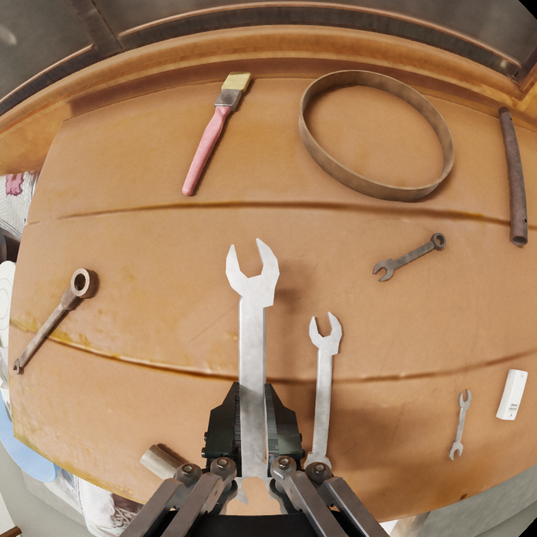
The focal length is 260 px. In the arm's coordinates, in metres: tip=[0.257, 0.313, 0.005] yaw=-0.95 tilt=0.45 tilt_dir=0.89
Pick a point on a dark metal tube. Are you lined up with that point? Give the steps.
Dark metal tube: pixel (518, 235)
Spot straight below the gripper: (258, 371)
Error right in the picture ≈ 0.257 m
Error up in the picture ≈ 0.101 m
Picture right, in the arm's axes = (cos(yaw), sin(yaw)) = (cos(-0.95), sin(-0.95)) = (0.582, -0.813)
Picture up, in the arm's axes = (-sin(yaw), cos(yaw)) = (0.813, 0.582)
Move = error right · picture right + error up · picture up = 0.257 · (0.582, -0.813) + 0.101 · (0.813, 0.582) = (0.232, -0.150) m
New position = tip + move = (0.257, 0.313) + (0.232, -0.150) = (0.489, 0.163) m
Distance to move = √(0.232² + (-0.150)²) = 0.276 m
Lined up (within 0.02 m)? 0.276 ≥ 0.02, so no
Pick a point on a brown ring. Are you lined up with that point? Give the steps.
Brown ring: pixel (339, 175)
Spot straight below the gripper: (258, 371)
Error right in the picture ≈ 0.068 m
Error up in the picture ≈ 0.153 m
Picture right, in the arm's axes = (cos(yaw), sin(yaw)) = (cos(-0.95), sin(-0.95)) = (0.582, -0.813)
Picture up, in the arm's axes = (-sin(yaw), cos(yaw)) = (0.813, 0.582)
Move = error right · picture right + error up · picture up = 0.068 · (0.582, -0.813) + 0.153 · (0.813, 0.582) = (0.164, 0.034) m
New position = tip + move = (0.257, 0.313) + (0.164, 0.034) = (0.421, 0.347) m
Distance to move = √(0.164² + 0.034²) = 0.167 m
Lined up (within 0.02 m)? 0.167 ≥ 0.02, so no
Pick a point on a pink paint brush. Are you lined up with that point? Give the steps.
Pink paint brush: pixel (241, 80)
Spot straight below the gripper: (258, 371)
Error right in the picture ≈ -0.017 m
Error up in the picture ≈ 0.290 m
Picture right, in the arm's axes = (cos(yaw), sin(yaw)) = (cos(-0.95), sin(-0.95)) = (0.582, -0.813)
Picture up, in the arm's axes = (-sin(yaw), cos(yaw)) = (0.813, 0.582)
Move = error right · picture right + error up · picture up = -0.017 · (0.582, -0.813) + 0.290 · (0.813, 0.582) = (0.226, 0.183) m
New position = tip + move = (0.257, 0.313) + (0.226, 0.183) = (0.483, 0.496) m
Distance to move = √(0.226² + 0.183²) = 0.291 m
Lined up (within 0.02 m)? 0.291 ≥ 0.02, so no
